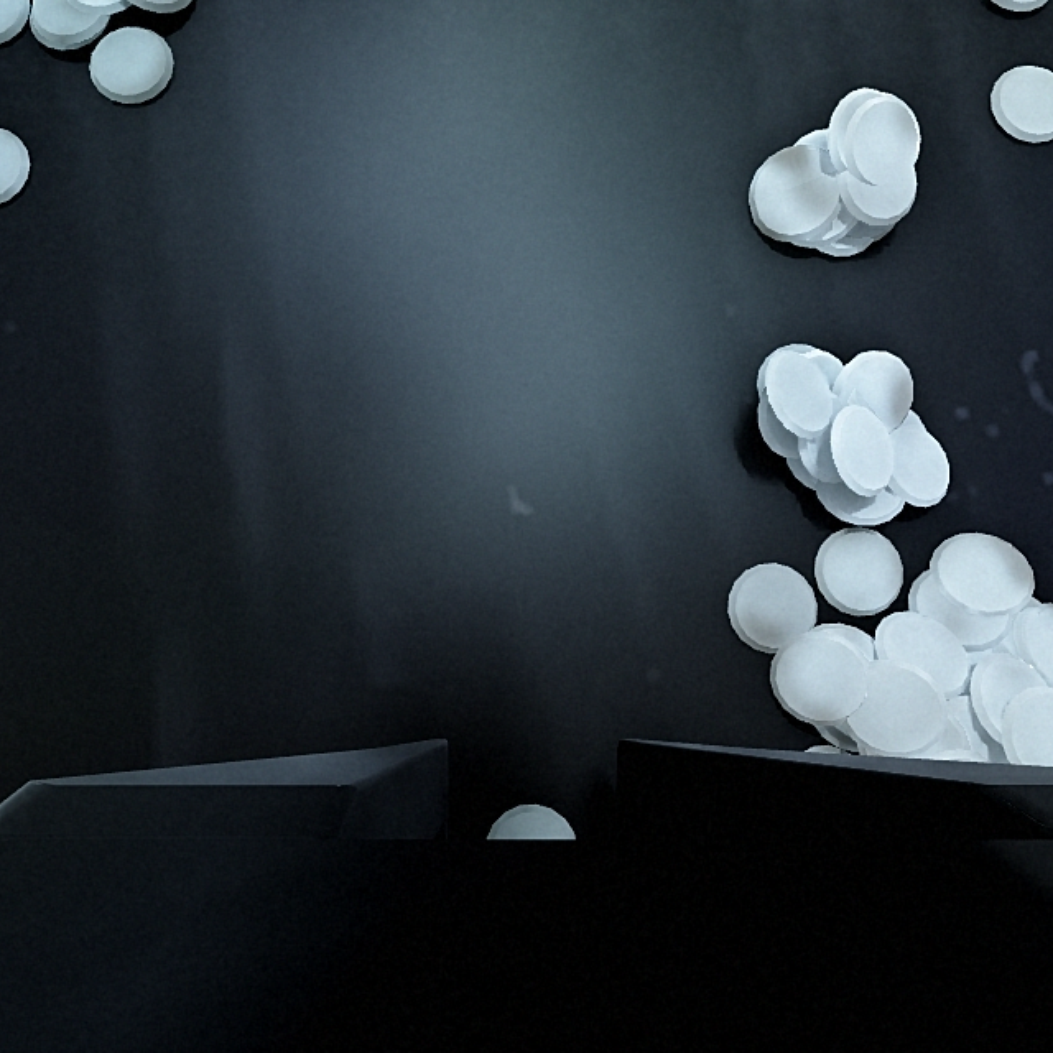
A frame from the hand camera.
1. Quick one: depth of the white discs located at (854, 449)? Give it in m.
0.120 meters from the camera.
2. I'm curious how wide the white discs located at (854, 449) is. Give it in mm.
Maybe 24 millimeters.
